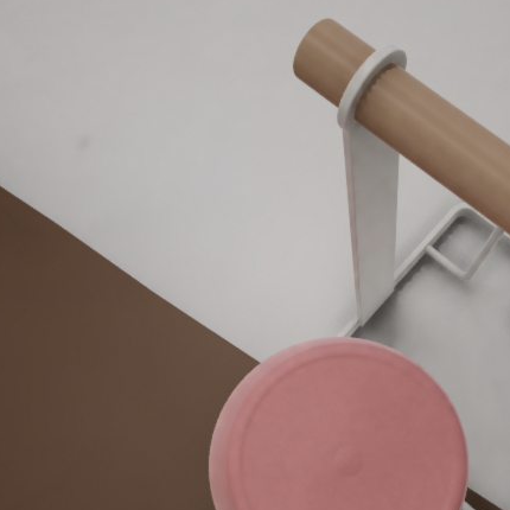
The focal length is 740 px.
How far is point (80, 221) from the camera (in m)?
0.354
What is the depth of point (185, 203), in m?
0.353
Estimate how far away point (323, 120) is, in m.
0.360
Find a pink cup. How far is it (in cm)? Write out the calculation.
Pixel: (345, 476)
Opposite edges: (208, 466), (468, 466)
Size in the image = 468 − 208 = 260 px
Real size ≈ 6.1 cm
Distance = focal length × real size ÷ size in the image = 740 × 6.1 ÷ 260 = 17.4 cm
